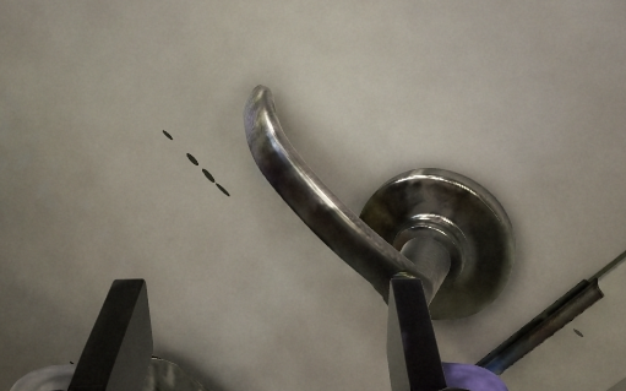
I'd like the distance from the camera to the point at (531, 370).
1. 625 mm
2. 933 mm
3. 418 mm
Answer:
3
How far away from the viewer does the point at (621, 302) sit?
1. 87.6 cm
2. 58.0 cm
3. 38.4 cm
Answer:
3
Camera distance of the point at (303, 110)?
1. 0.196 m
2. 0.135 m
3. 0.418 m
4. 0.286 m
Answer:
3
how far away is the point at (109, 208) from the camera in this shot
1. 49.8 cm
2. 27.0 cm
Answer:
1
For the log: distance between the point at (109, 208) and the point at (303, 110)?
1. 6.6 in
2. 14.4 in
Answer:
1
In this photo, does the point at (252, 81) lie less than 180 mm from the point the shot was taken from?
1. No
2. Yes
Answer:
1
